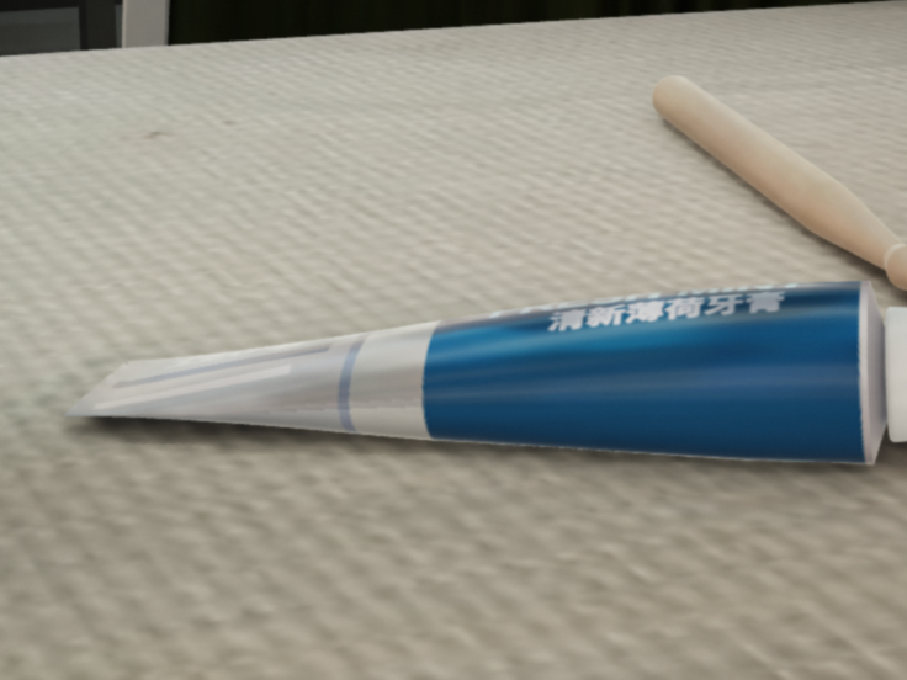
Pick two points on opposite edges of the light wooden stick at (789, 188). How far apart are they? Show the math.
Real size ≈ 1.5 cm
Endpoints: (778, 206), (809, 161)
Size in pixels = √((809 − 778)² + (206 − 161)²) = 55 px
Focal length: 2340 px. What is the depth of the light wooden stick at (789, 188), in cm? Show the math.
Depth = focal length × real size ÷ size in pixels = 2340 × 1.5 ÷ 55 = 63.8 cm
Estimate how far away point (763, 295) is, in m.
0.455
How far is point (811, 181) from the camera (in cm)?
63.0
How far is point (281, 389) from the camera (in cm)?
46.4
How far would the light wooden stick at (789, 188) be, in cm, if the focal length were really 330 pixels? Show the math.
Depth = focal length × real size ÷ size in pixels = 330 × 1.5 ÷ 55 = 9.0 cm
